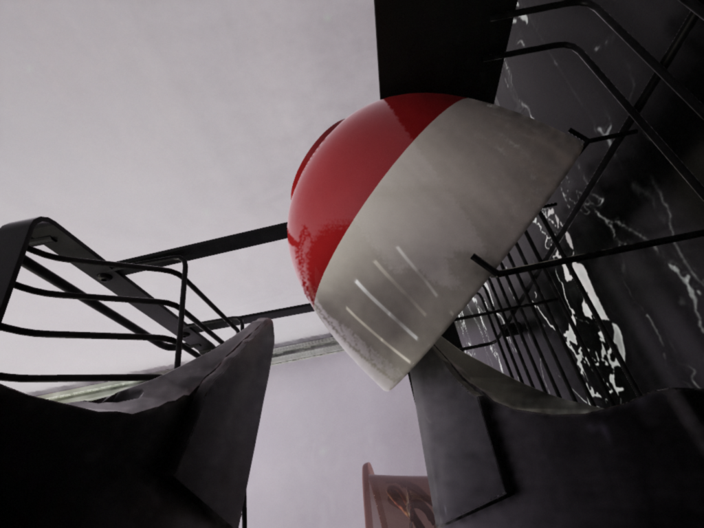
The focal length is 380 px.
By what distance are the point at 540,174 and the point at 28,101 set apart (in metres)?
0.330

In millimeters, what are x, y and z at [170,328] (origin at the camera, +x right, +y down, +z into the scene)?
(-137, 49, 288)

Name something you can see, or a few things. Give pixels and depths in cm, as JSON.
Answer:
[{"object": "black dish rack", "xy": [419, 54], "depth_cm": 14.2}]

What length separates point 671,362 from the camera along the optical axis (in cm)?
15.2

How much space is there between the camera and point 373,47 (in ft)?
0.888

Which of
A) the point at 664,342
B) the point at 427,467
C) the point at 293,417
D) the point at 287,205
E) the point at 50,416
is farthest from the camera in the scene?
the point at 293,417

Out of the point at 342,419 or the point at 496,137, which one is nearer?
the point at 496,137

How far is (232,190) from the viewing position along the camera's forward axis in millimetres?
374

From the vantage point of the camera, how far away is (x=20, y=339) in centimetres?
58.2

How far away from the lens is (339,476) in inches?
27.80

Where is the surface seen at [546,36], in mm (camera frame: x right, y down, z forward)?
(97, -113, 189)

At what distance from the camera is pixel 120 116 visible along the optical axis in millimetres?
284

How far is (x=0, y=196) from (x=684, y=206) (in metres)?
0.467

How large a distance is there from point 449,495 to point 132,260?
7.85 inches

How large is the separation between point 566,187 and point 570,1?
91 millimetres

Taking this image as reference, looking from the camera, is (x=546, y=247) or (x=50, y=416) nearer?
(x=50, y=416)

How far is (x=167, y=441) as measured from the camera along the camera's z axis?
0.229ft

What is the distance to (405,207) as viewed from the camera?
9.9 cm
